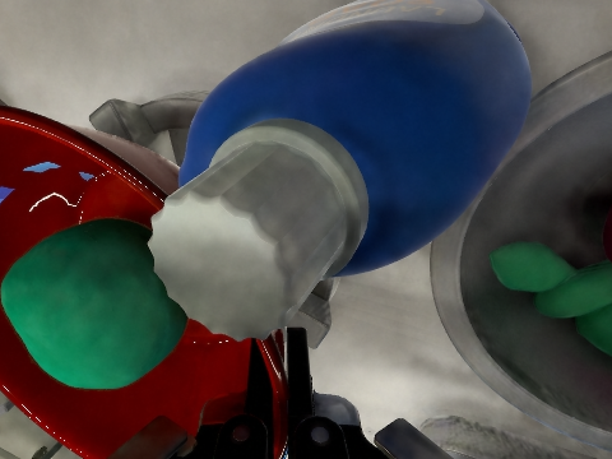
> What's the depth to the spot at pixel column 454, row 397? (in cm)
Approx. 20.9 centimeters
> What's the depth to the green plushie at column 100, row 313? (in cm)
Approx. 13.6 centimeters
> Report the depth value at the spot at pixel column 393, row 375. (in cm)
Approx. 21.7 centimeters
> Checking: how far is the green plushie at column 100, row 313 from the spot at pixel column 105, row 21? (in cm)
Approx. 12.9 centimeters
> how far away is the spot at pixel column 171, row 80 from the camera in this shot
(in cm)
Approx. 18.8 centimeters
